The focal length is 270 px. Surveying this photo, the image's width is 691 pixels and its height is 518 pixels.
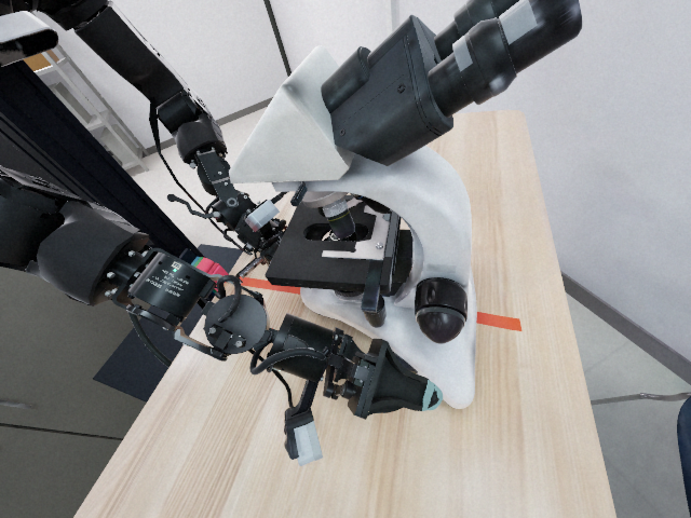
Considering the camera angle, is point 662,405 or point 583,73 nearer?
point 583,73

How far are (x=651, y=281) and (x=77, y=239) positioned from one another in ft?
4.343

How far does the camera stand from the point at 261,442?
0.359 m

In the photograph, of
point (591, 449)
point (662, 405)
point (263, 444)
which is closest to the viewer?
point (591, 449)

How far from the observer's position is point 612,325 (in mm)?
1001

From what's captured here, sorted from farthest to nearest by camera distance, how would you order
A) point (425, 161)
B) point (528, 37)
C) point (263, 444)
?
point (263, 444) → point (425, 161) → point (528, 37)

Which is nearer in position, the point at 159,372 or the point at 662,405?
the point at 159,372

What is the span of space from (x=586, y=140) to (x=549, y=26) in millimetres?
976

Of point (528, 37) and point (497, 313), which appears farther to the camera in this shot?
point (497, 313)

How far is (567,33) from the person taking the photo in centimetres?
11.5

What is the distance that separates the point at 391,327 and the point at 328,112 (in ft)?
0.900

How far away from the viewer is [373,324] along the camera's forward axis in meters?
0.334

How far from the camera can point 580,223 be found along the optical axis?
3.085ft

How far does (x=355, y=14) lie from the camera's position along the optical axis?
1526 millimetres

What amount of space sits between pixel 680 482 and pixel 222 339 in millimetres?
1268

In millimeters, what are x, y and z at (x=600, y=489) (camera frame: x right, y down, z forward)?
(260, 235, 272)

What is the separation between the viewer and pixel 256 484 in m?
0.332

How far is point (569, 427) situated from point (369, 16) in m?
1.866

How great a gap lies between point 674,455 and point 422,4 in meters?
1.760

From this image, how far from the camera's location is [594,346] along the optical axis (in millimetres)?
977

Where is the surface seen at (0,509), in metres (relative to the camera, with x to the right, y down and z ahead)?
(-0.915, 0.666, 0.708)

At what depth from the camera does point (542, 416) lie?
318mm

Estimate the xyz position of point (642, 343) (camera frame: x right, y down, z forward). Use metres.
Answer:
(1.037, 0.296, 0.932)
